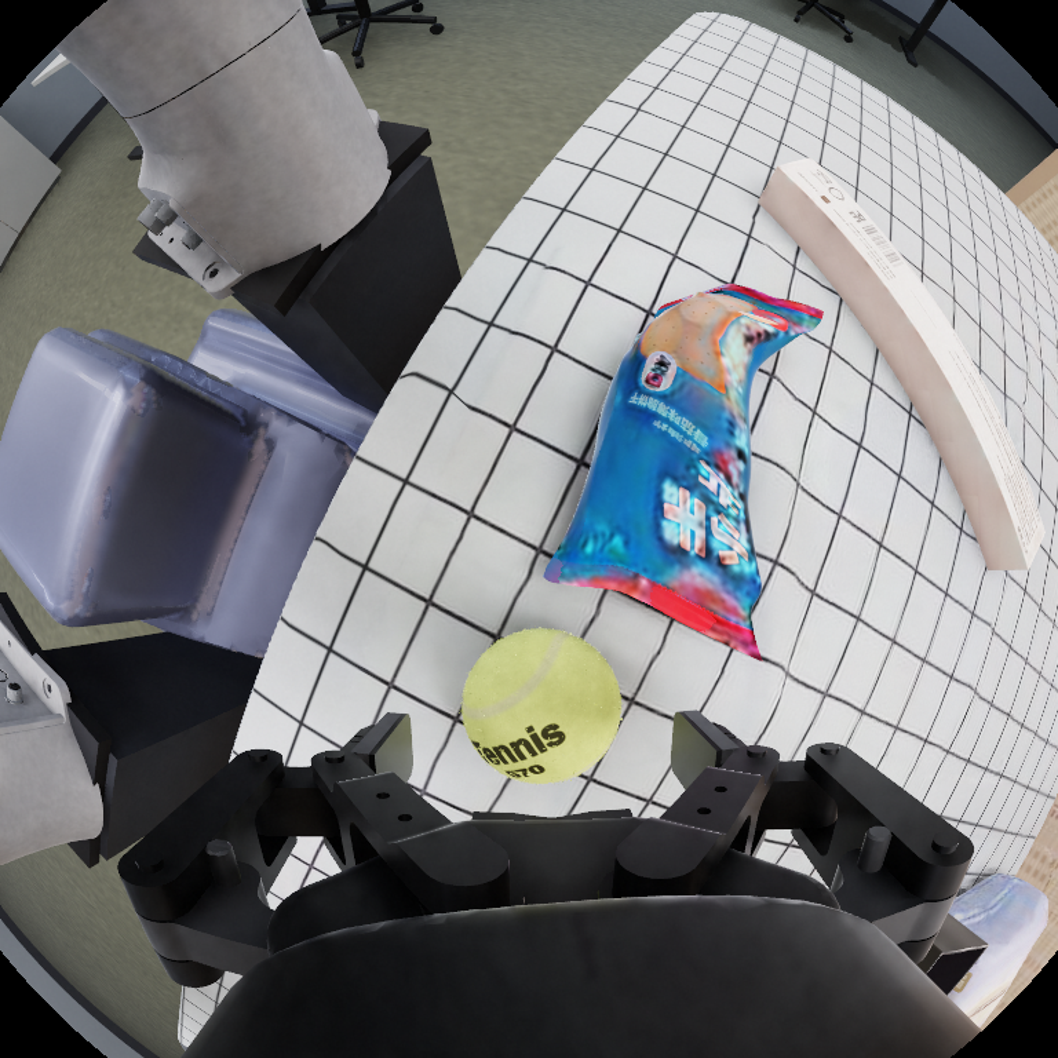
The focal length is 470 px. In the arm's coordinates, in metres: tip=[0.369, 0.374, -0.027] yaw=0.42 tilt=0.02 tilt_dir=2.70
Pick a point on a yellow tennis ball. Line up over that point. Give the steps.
Yellow tennis ball: at (555, 682)
Spot straight below the gripper: (542, 726)
Offset right in the image ≈ 0.006 m
Offset up in the image ≈ 0.015 m
Image right, in the arm's axes = (cos(yaw), sin(yaw)) = (cos(0.42), sin(0.42)) = (0.913, 0.408)
Image up, in the arm's axes = (-sin(yaw), cos(yaw)) = (-0.408, 0.913)
Move = offset right · image right + offset up · image up = 0.006 · (0.913, 0.408) + 0.015 · (-0.408, 0.913) = (-0.001, 0.016) m
Goal = tip + move = (0.369, 0.374) + (-0.001, 0.016) = (0.368, 0.390) m
Distance to move = √((-0.001)² + 0.016²) = 0.016 m
Lined up before the move (within 0.02 m)? 0.016 < 0.02, so yes
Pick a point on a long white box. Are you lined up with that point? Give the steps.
Long white box: at (820, 211)
Spot straight below the gripper: (542, 726)
Offset right in the image ≈ 0.178 m
Offset up in the image ≈ 0.270 m
Image right, in the arm's axes = (cos(yaw), sin(yaw)) = (cos(0.42), sin(0.42)) = (0.913, 0.408)
Image up, in the arm's axes = (-sin(yaw), cos(yaw)) = (-0.408, 0.913)
Move = offset right · image right + offset up · image up = 0.178 · (0.913, 0.408) + 0.270 · (-0.408, 0.913) = (0.052, 0.319) m
Goal = tip + move = (0.369, 0.374) + (0.052, 0.319) = (0.421, 0.693) m
Distance to move = √(0.052² + 0.319²) = 0.323 m
Lined up (within 0.02 m)? 0.323 ≥ 0.02, so no
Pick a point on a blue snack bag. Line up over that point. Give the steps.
Blue snack bag: at (667, 445)
Spot straight below the gripper: (542, 726)
Offset right in the image ≈ 0.051 m
Offset up in the image ≈ 0.104 m
Image right, in the arm's axes = (cos(yaw), sin(yaw)) = (cos(0.42), sin(0.42)) = (0.913, 0.408)
Image up, in the arm's axes = (-sin(yaw), cos(yaw)) = (-0.408, 0.913)
Move = offset right · image right + offset up · image up = 0.051 · (0.913, 0.408) + 0.104 · (-0.408, 0.913) = (0.004, 0.116) m
Goal = tip + move = (0.369, 0.374) + (0.004, 0.116) = (0.373, 0.490) m
Distance to move = √(0.004² + 0.116²) = 0.116 m
Lined up before the move (within 0.02 m)? 0.116 ≥ 0.02, so no
